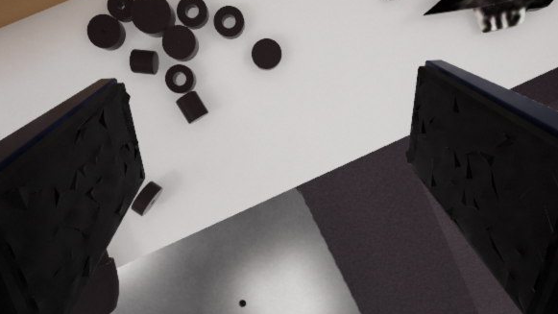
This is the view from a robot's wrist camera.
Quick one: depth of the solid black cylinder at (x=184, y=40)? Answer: 9.4 inches
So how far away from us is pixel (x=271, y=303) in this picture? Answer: 25.1 inches
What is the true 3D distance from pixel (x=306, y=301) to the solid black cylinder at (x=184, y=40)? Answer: 20.5 inches
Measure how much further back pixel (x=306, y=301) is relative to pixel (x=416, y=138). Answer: 21.5 inches
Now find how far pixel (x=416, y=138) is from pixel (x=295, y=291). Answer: 23.3 inches
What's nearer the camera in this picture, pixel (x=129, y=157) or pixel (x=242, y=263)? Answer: pixel (x=129, y=157)
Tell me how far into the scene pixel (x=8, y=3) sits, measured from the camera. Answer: 8.9 inches
